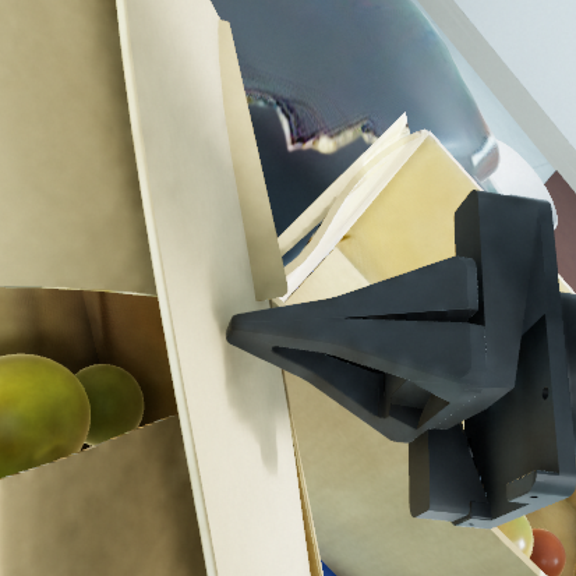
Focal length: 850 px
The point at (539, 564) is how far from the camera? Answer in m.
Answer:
0.665
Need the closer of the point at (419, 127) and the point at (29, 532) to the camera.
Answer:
point at (29, 532)
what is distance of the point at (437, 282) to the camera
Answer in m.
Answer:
0.267
